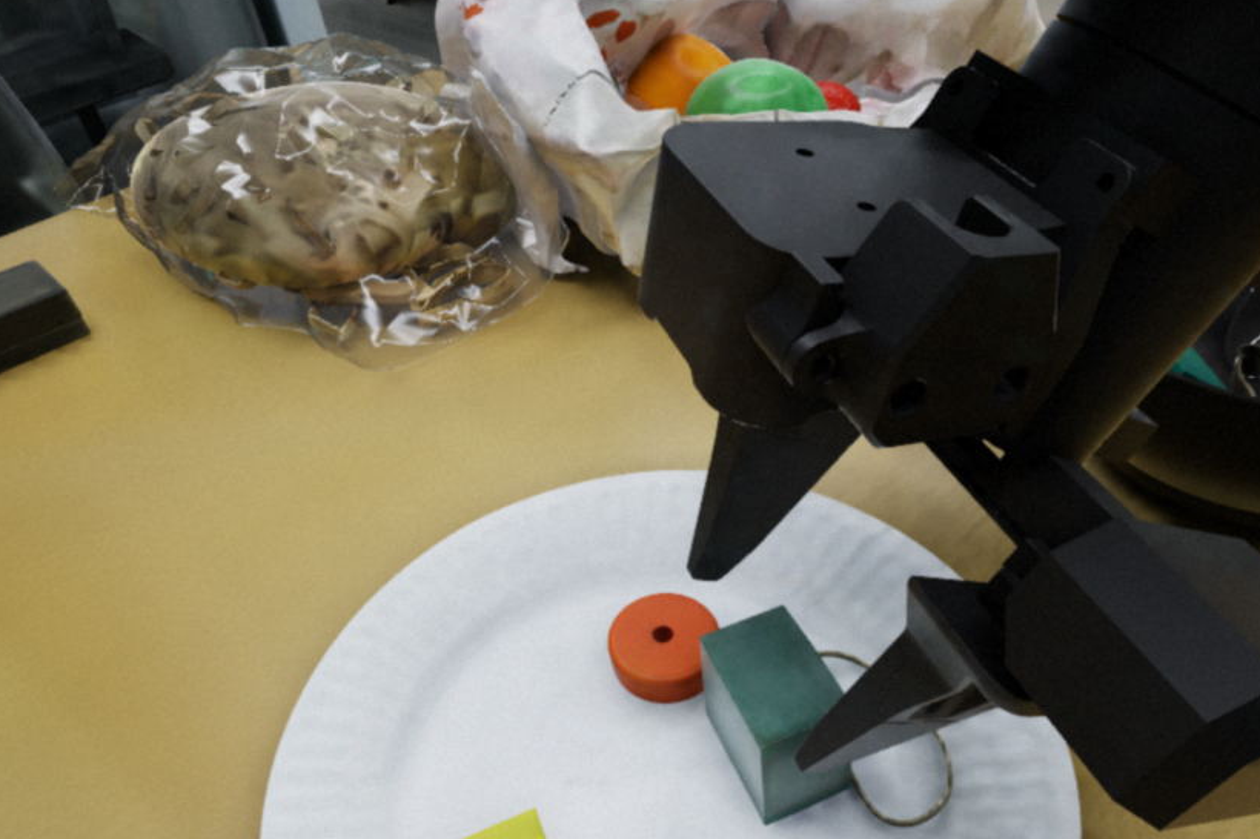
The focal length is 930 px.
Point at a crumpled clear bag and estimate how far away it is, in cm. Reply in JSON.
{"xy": [417, 211], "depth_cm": 45.1}
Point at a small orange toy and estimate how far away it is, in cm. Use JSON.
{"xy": [646, 649], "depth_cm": 29.5}
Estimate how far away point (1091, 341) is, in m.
0.165
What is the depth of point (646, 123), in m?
0.393
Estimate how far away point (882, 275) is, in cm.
12.7
